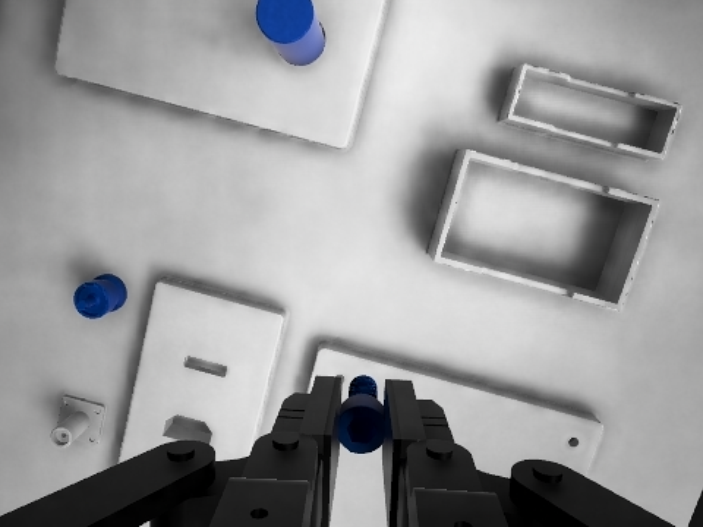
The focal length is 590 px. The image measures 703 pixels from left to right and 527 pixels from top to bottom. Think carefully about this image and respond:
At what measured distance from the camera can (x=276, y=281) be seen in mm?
225

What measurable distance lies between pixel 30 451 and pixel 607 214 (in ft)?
0.81

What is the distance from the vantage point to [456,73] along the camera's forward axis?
0.690 ft

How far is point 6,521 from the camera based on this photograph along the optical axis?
83mm

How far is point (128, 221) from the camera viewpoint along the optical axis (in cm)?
22.2

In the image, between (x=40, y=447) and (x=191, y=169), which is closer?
(x=191, y=169)

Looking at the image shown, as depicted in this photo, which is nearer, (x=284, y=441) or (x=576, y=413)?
(x=284, y=441)

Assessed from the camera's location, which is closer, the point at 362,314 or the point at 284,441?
the point at 284,441

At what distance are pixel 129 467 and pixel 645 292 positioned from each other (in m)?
0.19

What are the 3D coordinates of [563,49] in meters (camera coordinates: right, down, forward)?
(0.074, -0.075, 0.208)

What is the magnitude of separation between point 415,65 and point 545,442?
0.15 meters

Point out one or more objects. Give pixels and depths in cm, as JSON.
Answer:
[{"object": "small blue bolt", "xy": [356, 419], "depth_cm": 15.0}, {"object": "blue cylinder", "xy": [279, 22], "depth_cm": 16.2}]

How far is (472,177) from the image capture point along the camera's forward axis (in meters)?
0.22

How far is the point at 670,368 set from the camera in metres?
0.23

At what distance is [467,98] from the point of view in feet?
0.69

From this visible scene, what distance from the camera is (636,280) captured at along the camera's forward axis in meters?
0.22

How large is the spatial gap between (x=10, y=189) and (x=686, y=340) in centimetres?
26.1

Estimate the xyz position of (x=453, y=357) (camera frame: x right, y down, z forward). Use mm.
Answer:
(39, 36, 227)
